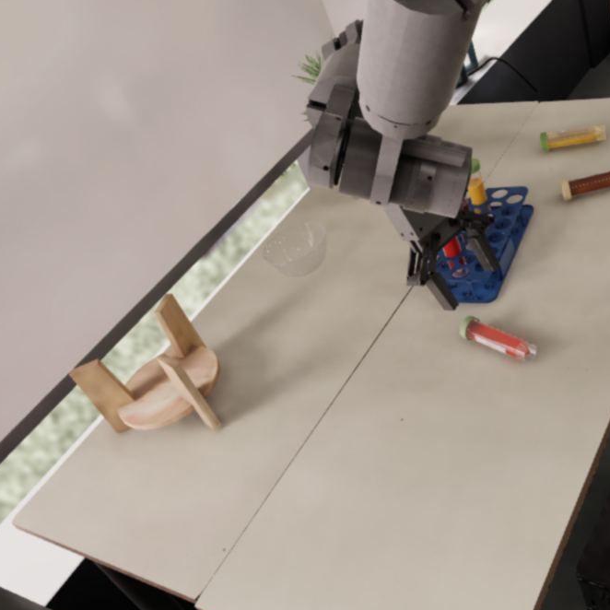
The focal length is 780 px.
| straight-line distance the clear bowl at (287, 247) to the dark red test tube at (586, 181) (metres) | 0.56 |
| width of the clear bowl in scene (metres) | 0.11 |
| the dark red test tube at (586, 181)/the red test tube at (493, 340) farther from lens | dark red test tube |
